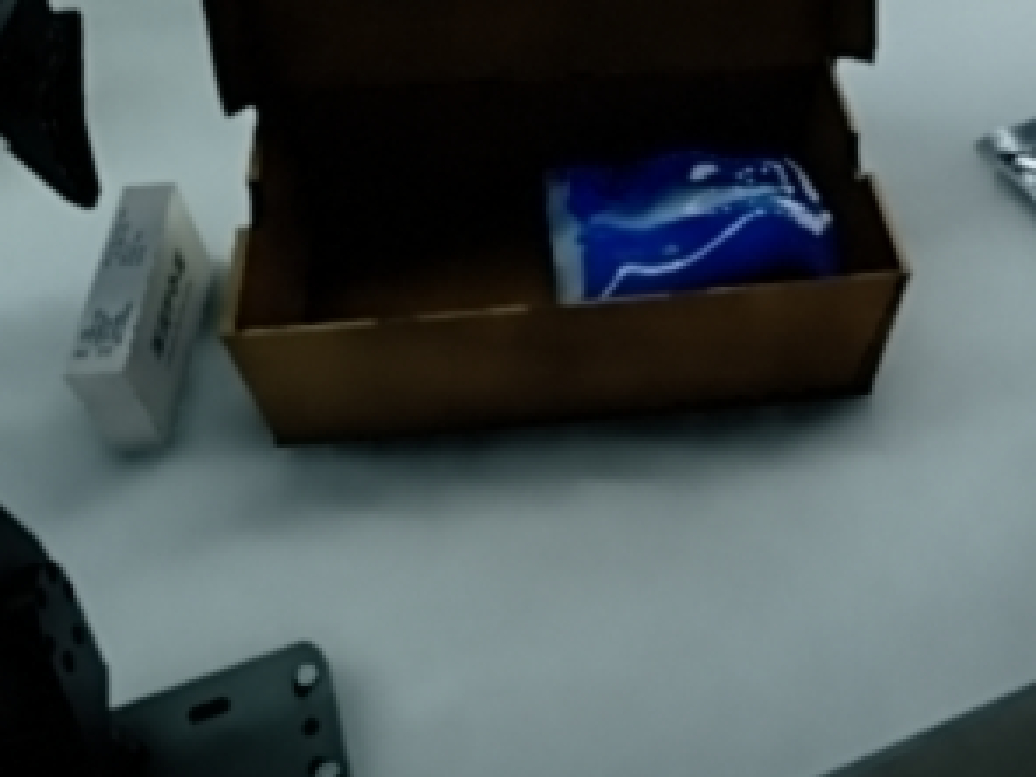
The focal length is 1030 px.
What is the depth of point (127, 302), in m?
0.473
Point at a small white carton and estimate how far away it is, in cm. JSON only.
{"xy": [120, 337], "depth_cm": 46.0}
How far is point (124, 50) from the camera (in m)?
0.702
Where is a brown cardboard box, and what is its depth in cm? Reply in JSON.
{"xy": [428, 57], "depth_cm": 52.2}
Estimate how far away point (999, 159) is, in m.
0.610
